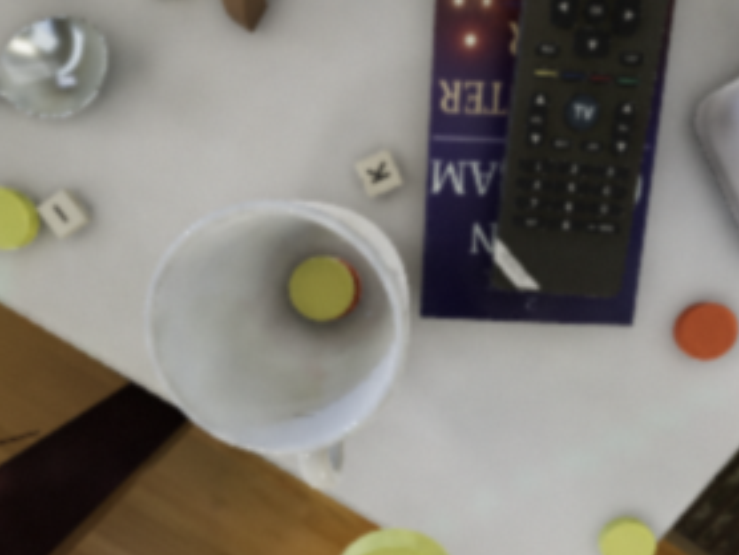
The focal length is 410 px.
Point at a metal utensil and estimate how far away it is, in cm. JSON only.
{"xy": [43, 65], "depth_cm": 20.6}
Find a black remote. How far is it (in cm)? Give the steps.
Pixel: (575, 19)
Edge pixels: (513, 70), (653, 86)
Size in the image = √((653 - 513)² + (86 - 70)²) = 141 px
True size ≈ 5.5 cm
Depth = focal length · true size / size in the image = 410 · 5.5 / 141 = 16.0 cm
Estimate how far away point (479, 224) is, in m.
0.191
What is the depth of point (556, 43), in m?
0.154
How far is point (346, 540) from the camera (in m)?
0.954
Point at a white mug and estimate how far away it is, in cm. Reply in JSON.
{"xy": [221, 277], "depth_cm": 16.8}
